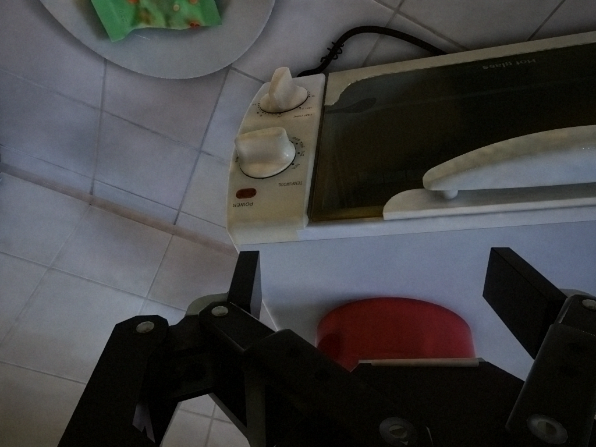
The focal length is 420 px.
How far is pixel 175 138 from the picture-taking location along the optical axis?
0.469 m

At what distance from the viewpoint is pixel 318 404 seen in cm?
7.8

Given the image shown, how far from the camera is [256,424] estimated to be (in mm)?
99

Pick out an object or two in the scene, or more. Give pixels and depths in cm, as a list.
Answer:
- black cord (363, 28): 35.6 cm

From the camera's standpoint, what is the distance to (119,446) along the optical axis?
0.073 m

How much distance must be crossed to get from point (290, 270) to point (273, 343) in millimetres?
193

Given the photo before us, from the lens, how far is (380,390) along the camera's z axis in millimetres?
89

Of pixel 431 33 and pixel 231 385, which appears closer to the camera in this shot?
pixel 231 385

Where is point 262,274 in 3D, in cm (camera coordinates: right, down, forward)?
(-2.5, 3.5, 29.3)

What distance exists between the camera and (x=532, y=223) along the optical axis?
23.0 cm

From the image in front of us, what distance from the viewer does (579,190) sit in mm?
220

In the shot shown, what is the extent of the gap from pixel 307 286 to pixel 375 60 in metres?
0.217

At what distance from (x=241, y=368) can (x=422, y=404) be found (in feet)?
0.133

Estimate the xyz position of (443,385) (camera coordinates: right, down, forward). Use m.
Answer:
(0.031, 0.035, 0.091)

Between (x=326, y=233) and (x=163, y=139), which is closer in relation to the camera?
(x=326, y=233)

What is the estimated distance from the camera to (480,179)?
21.7 centimetres

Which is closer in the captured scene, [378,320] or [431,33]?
[378,320]

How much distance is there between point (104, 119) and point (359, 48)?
282 mm
